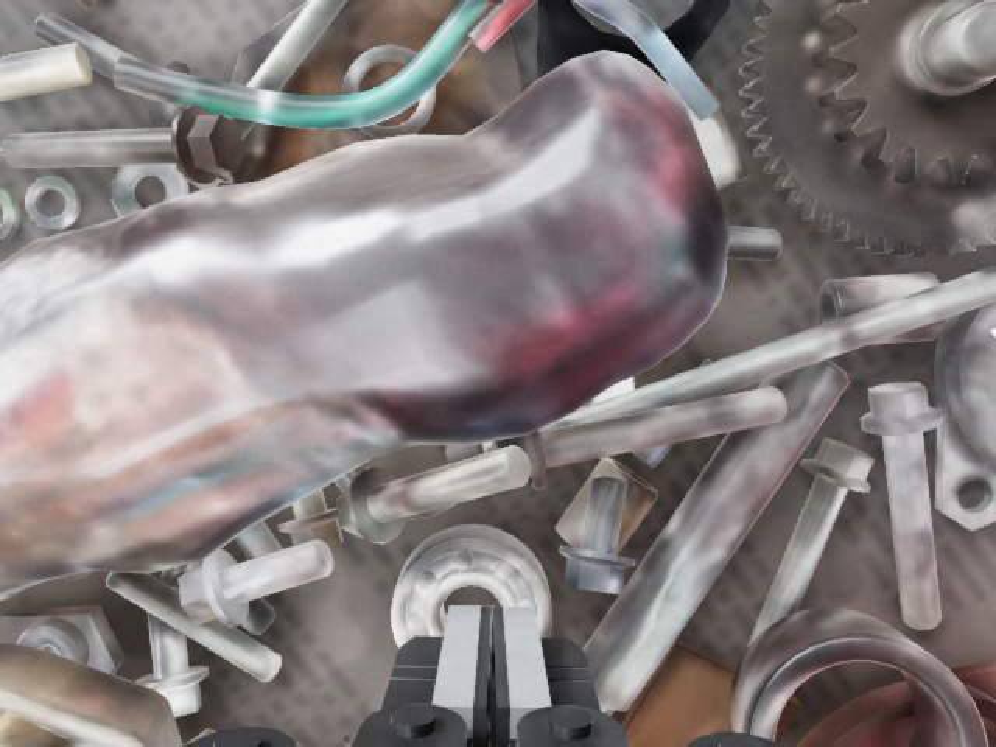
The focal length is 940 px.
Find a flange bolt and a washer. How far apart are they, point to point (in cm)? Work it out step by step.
Flange bolt: at (634, 433), depth ≈ 14.9 cm
Washer: at (350, 81), depth ≈ 15.9 cm
Difference in the image plane ≈ 7.5 cm
Depth difference = 15.9 − 14.9 = 1.0 cm
Straight-line distance = √(difference in the image plane² + depth difference²) = √(7.5² + 1.0²) = 7.6 cm
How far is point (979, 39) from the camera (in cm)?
13.2
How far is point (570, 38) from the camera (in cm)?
15.9
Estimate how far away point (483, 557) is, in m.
0.167
